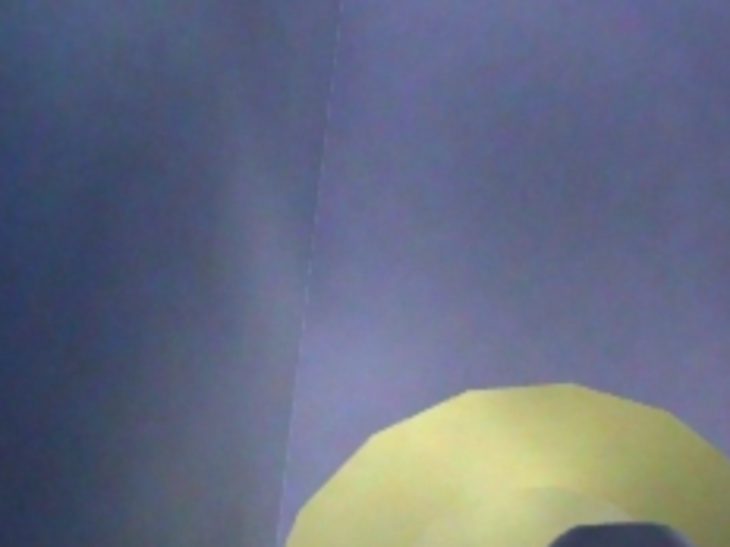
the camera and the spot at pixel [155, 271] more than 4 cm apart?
yes
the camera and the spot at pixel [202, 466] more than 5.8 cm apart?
yes
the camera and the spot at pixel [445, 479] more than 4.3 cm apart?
yes
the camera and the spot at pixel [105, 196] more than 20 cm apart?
no
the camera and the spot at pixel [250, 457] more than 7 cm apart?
yes
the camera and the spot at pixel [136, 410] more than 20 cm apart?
no
